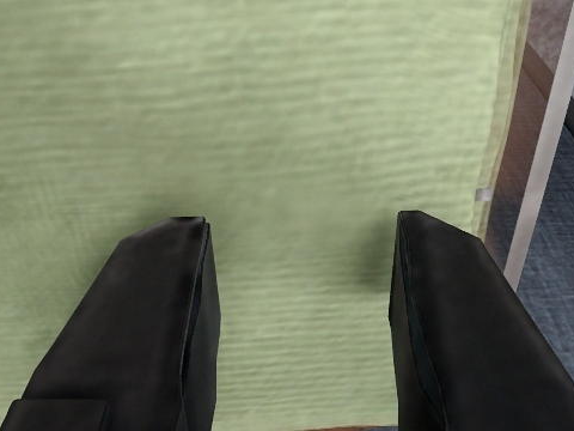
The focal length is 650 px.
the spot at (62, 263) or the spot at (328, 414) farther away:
spot at (328, 414)
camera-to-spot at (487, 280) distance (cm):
8.4
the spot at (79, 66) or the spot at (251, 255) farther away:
spot at (251, 255)
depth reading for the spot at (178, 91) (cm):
8.8
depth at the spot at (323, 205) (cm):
10.1
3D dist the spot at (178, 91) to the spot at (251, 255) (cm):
3.1
